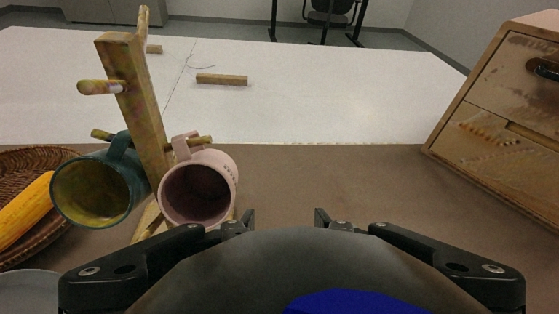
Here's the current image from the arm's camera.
Operator: The pink cup located at (183, 202) is how far from the camera?
Robot: It's 30.7 cm away.
Operator: Looking from the camera, how much further away is the dark teal cup located at (105, 196) than pixel (75, 295)?
Robot: 24.3 cm behind.
Operator: Give me the range from the camera to the wooden bar located at (207, 78).
Robot: It's about 82.7 cm away.
Operator: Tell which is farther away: pixel (501, 206) or pixel (182, 91).
Robot: I'd go with pixel (182, 91).
Operator: Is pixel (420, 292) more remote from the camera than pixel (157, 71)? Reply YES or NO.
Robot: NO.
